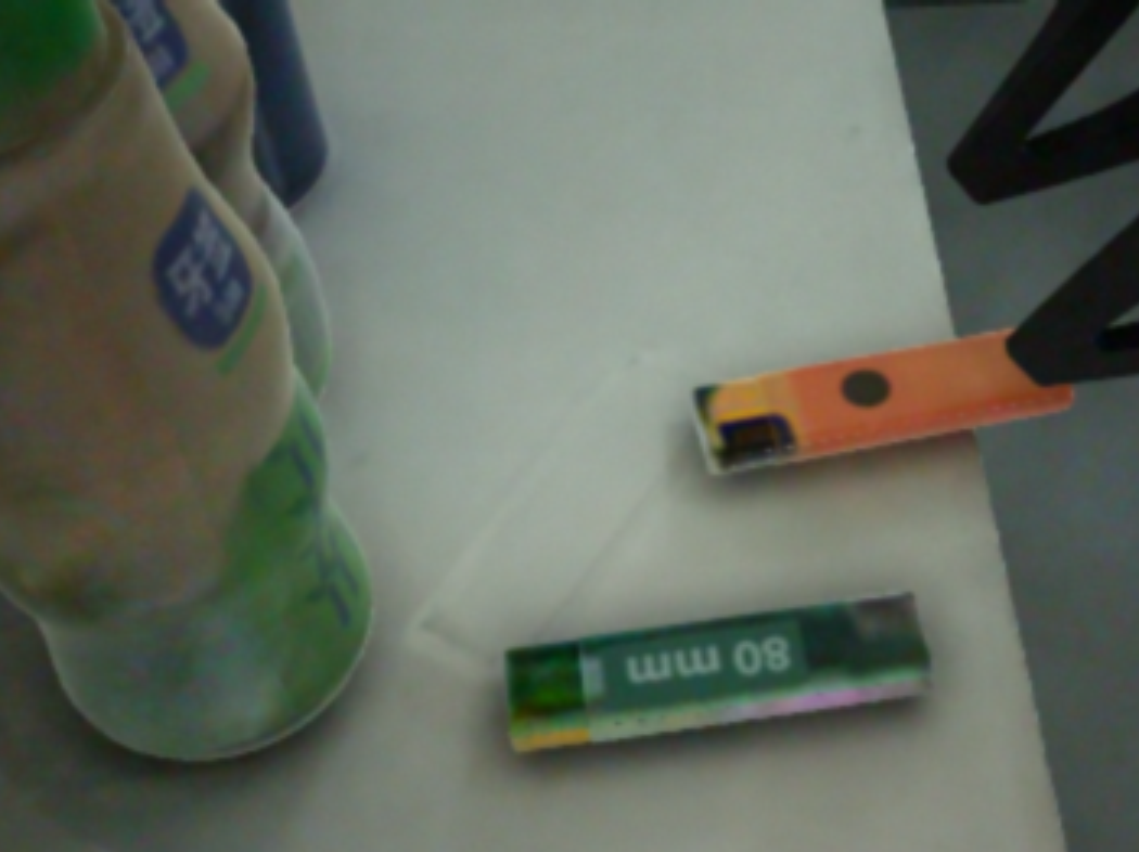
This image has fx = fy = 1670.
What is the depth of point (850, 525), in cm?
34.8
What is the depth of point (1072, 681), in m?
0.401
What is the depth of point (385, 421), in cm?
36.5
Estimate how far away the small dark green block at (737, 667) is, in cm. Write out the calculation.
Real size ≈ 7.9 cm
Edges: (508, 700), (926, 640)
Apparent size = √((926 - 508)² + (700 - 640)²) = 422 px
Distance = focal length × real size / apparent size = 1670 × 7.9 / 422 = 31.3 cm
